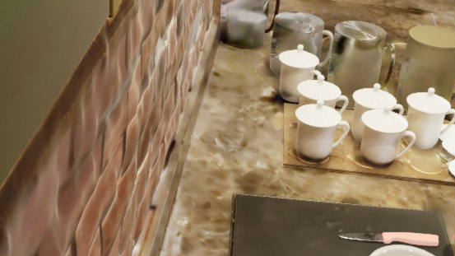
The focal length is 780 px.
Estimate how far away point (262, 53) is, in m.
2.135
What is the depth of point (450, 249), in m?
1.438
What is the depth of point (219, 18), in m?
2.174
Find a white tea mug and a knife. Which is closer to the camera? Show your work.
White tea mug: at (313, 137), depth: about 161.4 cm
Knife: at (407, 239), depth: about 143.5 cm
Compare the depths: 143.5 < 161.4
Answer: knife
